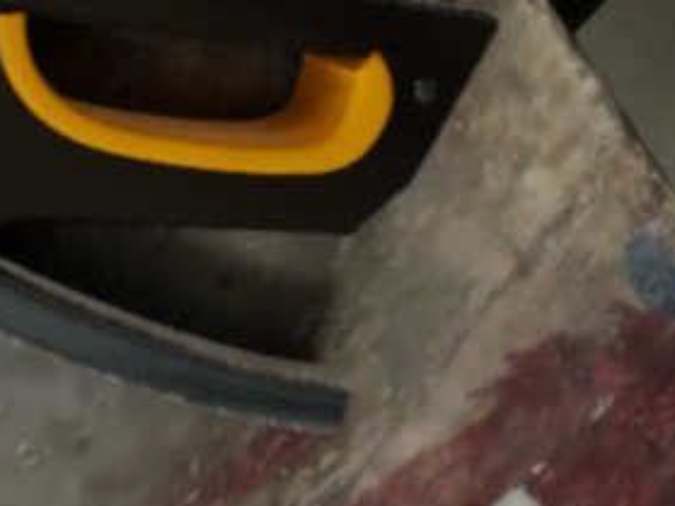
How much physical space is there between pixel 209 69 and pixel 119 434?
0.301ft

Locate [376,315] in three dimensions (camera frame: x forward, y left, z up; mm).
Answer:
(355, -10, -17)

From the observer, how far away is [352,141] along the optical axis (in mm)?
302

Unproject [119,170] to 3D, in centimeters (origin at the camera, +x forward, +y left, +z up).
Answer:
(27.4, 4.6, 1.7)

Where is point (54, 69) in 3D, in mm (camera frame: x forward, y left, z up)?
(284, 62, 40)

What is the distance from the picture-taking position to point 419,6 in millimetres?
303

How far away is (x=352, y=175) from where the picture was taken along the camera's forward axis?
0.308 meters

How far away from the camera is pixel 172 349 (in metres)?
0.299

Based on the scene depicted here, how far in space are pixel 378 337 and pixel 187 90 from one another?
0.307ft

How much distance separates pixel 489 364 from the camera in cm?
38.4

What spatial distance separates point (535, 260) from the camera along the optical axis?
1.252ft

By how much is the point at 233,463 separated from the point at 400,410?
5.3 cm

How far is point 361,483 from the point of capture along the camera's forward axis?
14.62 inches

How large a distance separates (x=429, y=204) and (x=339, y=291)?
0.112ft

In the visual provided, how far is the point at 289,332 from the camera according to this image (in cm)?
34.1

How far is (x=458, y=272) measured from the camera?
0.367m

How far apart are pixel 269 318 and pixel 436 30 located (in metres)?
0.085

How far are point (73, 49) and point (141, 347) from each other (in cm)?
6.7
